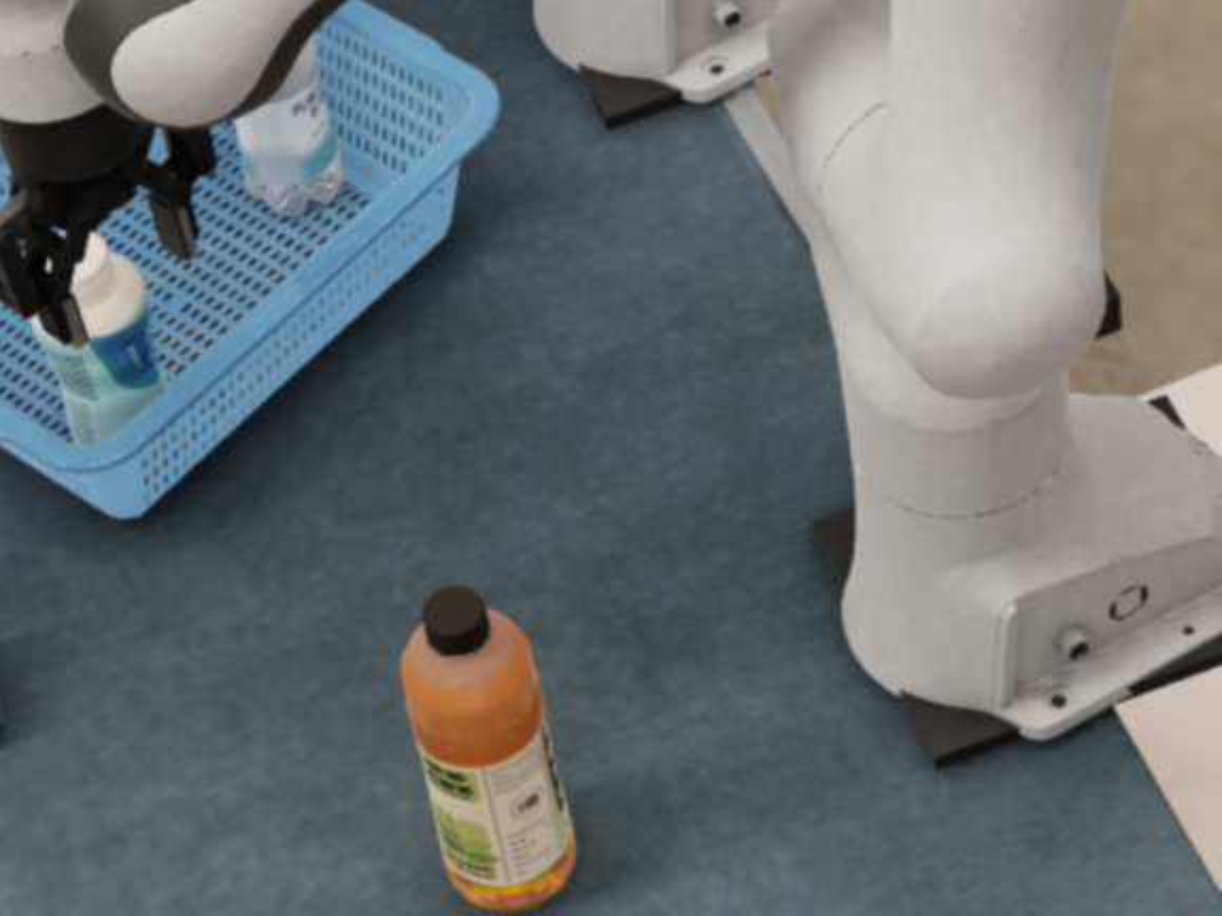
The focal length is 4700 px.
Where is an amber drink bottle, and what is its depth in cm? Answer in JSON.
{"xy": [506, 759], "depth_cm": 227.7}
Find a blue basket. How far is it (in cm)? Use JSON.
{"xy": [219, 381], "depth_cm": 263.6}
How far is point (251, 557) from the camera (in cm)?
255.4
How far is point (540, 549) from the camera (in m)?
2.53
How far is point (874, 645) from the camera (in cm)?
241.5
